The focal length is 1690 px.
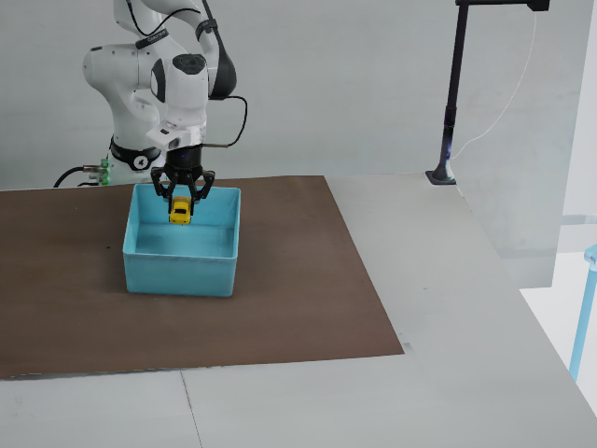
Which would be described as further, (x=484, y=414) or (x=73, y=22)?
(x=73, y=22)

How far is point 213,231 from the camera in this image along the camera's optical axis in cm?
381.7

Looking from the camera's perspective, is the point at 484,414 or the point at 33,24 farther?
the point at 33,24

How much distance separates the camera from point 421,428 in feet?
10.503

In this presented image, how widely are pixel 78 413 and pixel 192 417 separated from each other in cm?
21.3

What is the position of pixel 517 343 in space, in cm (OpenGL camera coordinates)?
(45.0, -24.6, -348.4)

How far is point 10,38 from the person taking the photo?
4.440m

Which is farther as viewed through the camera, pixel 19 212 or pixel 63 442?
pixel 19 212

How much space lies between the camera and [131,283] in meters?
3.556

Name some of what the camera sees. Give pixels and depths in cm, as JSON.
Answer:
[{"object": "yellow toy car", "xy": [177, 215], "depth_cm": 363.5}, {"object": "light blue rod", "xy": [585, 308], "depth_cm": 461.2}]

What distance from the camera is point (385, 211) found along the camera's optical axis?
3960 mm

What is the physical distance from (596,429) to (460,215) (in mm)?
863

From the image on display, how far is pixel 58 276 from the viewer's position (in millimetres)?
3614

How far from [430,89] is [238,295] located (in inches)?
54.48

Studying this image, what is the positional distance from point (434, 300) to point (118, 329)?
2.236ft

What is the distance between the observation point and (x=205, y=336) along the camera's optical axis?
11.286 ft

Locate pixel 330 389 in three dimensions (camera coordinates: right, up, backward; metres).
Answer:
(0.063, -0.322, -3.299)

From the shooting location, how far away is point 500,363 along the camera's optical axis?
11.205 feet
